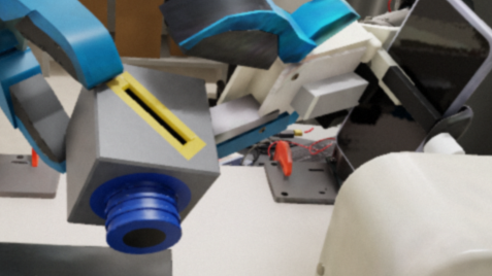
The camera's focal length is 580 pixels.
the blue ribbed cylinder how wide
4.0 cm

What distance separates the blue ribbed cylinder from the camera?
30.4 cm

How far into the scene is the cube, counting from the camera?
31.4 cm

